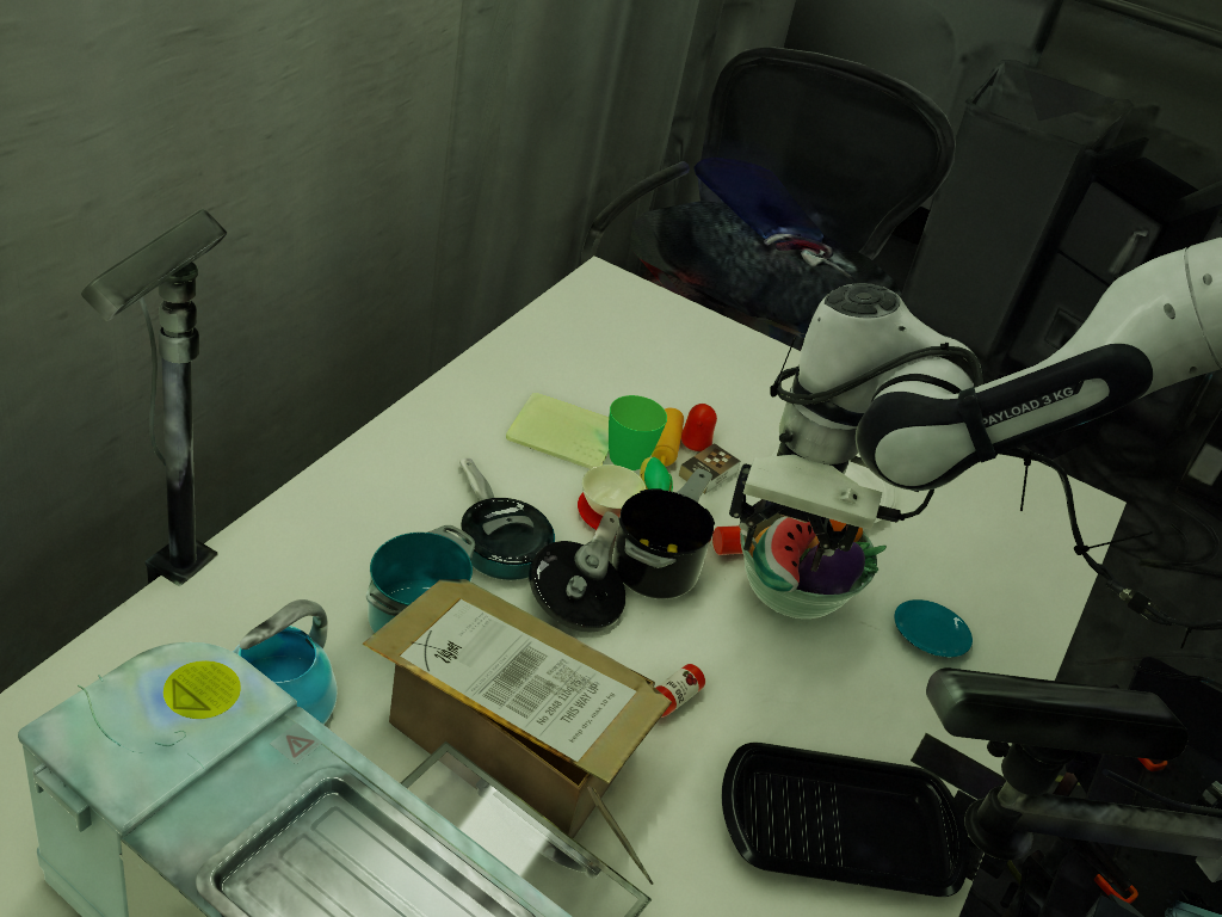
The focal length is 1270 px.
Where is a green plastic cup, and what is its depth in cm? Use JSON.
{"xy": [635, 436], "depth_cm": 165.0}
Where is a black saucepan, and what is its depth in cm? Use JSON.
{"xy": [671, 510], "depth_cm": 157.6}
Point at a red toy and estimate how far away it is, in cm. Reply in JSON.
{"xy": [699, 429], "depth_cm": 173.9}
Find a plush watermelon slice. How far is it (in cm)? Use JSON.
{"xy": [782, 547], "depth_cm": 144.6}
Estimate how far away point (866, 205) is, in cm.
258.5
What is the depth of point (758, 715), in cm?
142.2
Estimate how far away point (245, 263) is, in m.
1.710
